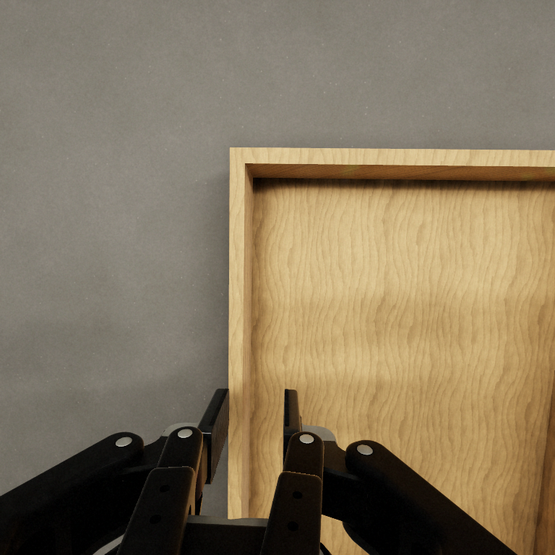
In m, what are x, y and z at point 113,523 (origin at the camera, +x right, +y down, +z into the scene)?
(-0.051, 0.077, 0.098)

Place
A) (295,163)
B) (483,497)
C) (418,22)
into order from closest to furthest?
(295,163), (418,22), (483,497)

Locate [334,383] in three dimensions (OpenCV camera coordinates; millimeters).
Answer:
(38, 70, 210)

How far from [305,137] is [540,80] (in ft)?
0.472

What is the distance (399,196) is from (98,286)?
0.676ft

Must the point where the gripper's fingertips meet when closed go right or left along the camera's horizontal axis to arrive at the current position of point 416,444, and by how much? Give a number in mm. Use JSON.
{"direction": "right", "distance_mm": 103}

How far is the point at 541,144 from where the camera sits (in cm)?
19.3

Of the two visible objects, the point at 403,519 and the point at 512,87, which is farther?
the point at 512,87

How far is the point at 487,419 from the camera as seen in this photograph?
8.20 inches

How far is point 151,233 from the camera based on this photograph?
0.688 feet

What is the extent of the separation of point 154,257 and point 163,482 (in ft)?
0.510

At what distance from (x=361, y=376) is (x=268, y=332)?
0.224ft

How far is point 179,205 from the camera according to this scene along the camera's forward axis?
207 mm

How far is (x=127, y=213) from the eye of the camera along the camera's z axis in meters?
0.209

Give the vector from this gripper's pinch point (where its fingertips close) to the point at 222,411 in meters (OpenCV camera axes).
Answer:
(-0.014, -0.006, -0.018)

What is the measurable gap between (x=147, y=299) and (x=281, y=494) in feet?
0.550

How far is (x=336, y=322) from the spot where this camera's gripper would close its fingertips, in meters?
0.079

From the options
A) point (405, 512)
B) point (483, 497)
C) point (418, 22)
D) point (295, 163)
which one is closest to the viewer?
point (405, 512)

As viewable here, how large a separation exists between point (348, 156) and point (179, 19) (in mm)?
141

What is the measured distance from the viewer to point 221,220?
0.207 m

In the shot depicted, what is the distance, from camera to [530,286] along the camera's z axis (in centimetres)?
19.8

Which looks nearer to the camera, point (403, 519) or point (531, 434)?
point (403, 519)

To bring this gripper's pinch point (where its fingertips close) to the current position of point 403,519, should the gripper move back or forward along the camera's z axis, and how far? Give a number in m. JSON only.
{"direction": "back", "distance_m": 0.072}

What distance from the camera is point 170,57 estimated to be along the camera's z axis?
19.7cm

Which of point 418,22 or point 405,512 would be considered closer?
point 405,512

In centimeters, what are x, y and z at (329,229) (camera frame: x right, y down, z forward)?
(3.3, -3.0, 20.0)

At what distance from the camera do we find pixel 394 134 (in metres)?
0.197
